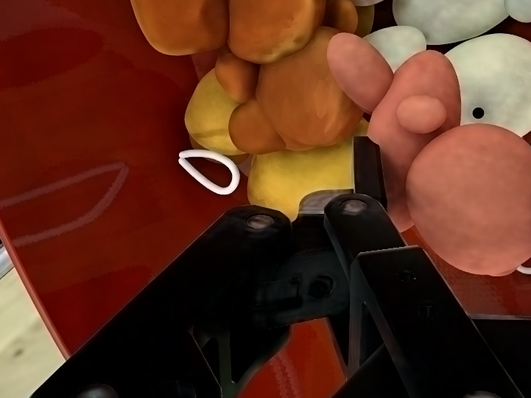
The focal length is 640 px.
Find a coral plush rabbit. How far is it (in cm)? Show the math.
Position in the image: (484, 191)
Endpoints: (328, 44), (530, 257)
Apparent size = √((530 - 328)² + (257 - 44)²) = 294 px
Actual size ≈ 7.2 cm
Depth = focal length × actual size / apparent size = 640 × 7.2 / 294 = 15.7 cm
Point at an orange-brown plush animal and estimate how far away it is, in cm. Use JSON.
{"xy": [276, 22], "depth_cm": 18.0}
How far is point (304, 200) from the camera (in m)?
0.139
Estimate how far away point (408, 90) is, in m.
0.161
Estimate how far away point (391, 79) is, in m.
0.166
